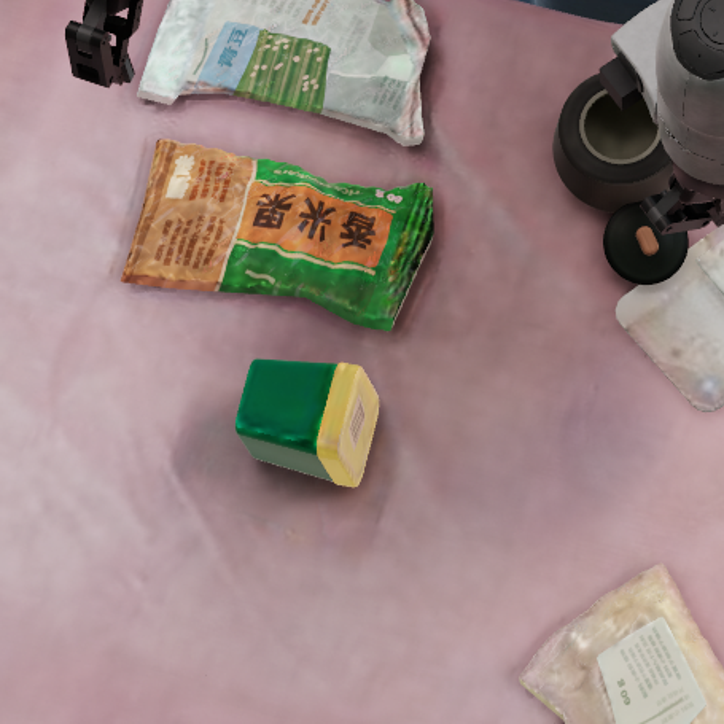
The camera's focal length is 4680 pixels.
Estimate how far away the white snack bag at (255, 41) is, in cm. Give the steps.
Actual size ~ 19.1 cm
Endpoints: (162, 21), (419, 77)
Size in the image = sqrt((419 - 162)**2 + (77 - 21)**2) = 263 px
Depth = focal length * actual size / size in the image = 4680 * 19.1 / 263 = 339.9 cm
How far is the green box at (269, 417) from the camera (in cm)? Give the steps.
Actual size ~ 6.0 cm
Endpoints: (237, 416), (321, 421)
Size in the image = sqrt((321 - 237)**2 + (421 - 416)**2) = 84 px
Depth = focal length * actual size / size in the image = 4680 * 6.0 / 84 = 334.3 cm
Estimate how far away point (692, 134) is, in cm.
291.7
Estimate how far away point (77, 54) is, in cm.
293.5
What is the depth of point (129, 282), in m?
3.30
